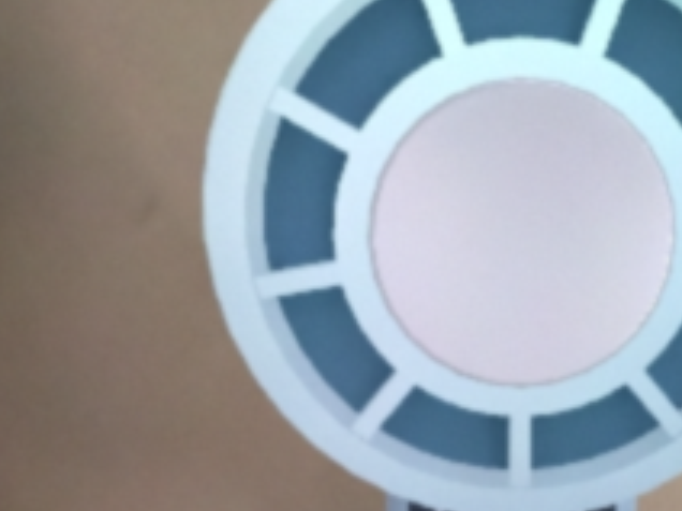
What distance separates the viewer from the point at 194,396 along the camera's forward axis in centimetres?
16.7

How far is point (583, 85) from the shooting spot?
5.2cm

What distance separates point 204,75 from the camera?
164 mm

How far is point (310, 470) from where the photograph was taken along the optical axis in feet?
0.529

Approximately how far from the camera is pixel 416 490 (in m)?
0.060

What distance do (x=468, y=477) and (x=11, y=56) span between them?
150 mm

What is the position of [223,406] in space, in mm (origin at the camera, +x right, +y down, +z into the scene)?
(-25, 35, 166)

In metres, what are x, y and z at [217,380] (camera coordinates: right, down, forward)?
(-0.026, 0.029, 0.166)

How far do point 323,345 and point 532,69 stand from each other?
0.094 ft

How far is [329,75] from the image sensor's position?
5.9 cm

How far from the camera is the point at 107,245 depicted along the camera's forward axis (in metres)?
0.170

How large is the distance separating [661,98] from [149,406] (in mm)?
142

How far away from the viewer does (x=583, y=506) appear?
5.7 centimetres
